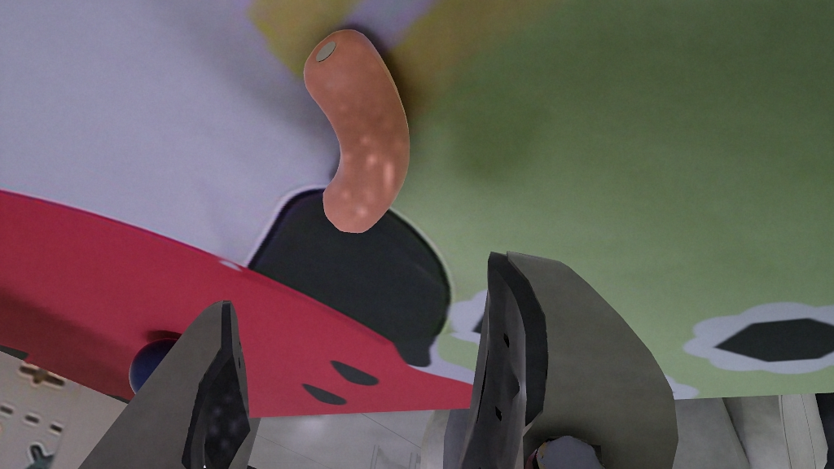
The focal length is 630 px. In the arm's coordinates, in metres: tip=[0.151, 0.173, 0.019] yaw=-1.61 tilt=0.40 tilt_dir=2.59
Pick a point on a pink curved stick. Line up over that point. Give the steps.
Pink curved stick: at (353, 78)
Going straight down, the gripper lands at: (398, 124)
Gap right in the image ≈ -0.010 m
Gap up in the image ≈ 0.017 m
Image right, in the arm's axes = (cos(yaw), sin(yaw)) = (cos(-1.61), sin(-1.61)) = (-0.039, -0.999)
Image up, in the arm's axes = (-sin(yaw), cos(yaw)) = (0.999, -0.039)
Move = gap right × image right + gap up × image up = -0.010 × (-0.039, -0.999) + 0.017 × (0.999, -0.039) = (0.017, 0.009) m
New position = tip + move = (0.151, 0.173) + (0.017, 0.009) = (0.168, 0.182) m
Distance to move = √(0.017² + 0.009²) = 0.019 m
Lined up to begin with (within 0.02 m)? 0.019 < 0.02, so yes
